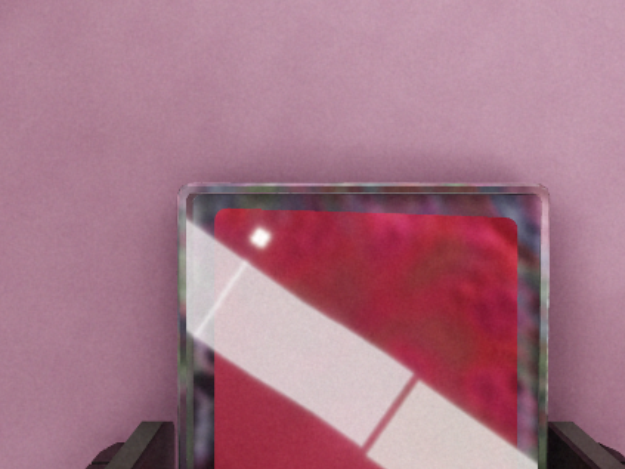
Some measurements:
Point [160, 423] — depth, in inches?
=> Somewhere near 5.6 in.
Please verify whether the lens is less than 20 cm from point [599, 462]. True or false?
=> True
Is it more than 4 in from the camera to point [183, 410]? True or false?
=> True
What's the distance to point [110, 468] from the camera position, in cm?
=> Point [110, 468] sits about 11.9 cm away.
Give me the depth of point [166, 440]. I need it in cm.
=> The depth is 13.9 cm.
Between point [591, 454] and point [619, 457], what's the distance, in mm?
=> ~13 mm
